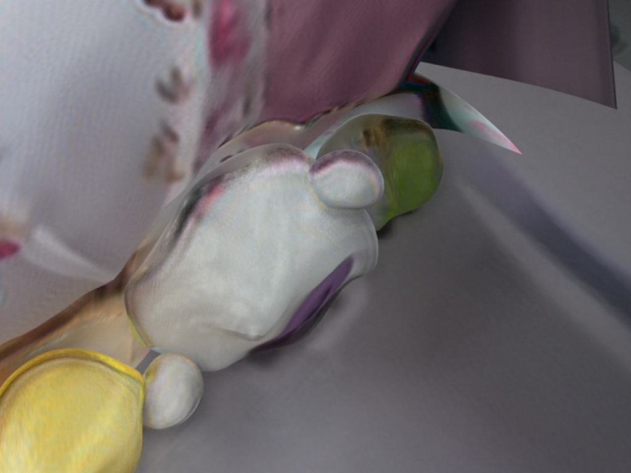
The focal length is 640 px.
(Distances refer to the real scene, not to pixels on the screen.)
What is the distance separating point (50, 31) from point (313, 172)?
0.134 metres

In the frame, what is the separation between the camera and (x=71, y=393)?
311 millimetres

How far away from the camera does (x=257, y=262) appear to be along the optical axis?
0.295 meters

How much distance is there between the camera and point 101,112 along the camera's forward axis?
9.92 inches

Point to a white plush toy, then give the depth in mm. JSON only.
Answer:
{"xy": [288, 243], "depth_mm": 296}

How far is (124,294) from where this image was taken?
35.5 centimetres

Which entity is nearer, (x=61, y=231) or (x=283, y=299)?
(x=61, y=231)

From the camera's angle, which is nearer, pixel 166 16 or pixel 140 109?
pixel 166 16

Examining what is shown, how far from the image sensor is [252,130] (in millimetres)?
333

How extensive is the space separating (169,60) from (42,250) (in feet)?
0.281

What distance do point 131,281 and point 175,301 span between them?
4.0 centimetres

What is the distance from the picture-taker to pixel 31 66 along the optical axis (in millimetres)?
221

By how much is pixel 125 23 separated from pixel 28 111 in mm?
46

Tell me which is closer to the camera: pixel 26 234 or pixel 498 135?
pixel 26 234

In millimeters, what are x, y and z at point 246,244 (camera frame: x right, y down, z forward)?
(-32, 4, 298)

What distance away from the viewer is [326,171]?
0.310 meters

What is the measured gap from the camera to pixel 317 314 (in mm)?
384

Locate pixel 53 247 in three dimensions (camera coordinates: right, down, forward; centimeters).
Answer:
(-10.0, 0.4, 24.6)
